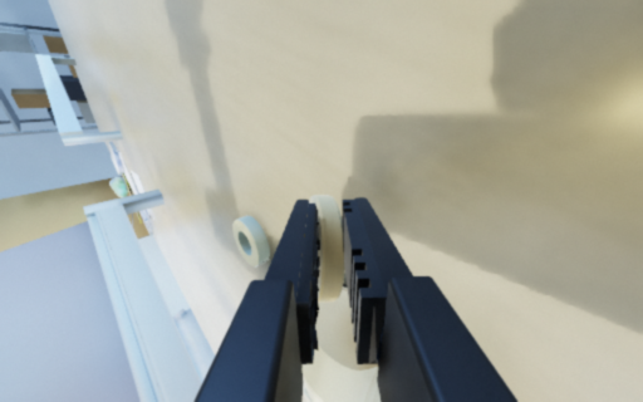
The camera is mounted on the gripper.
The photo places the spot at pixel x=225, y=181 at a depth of 9 inches.
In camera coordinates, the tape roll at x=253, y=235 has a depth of 8 inches.
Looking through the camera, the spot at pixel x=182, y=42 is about 8 inches away.
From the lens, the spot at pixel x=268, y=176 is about 7 inches away.
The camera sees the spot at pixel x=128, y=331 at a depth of 13 inches.
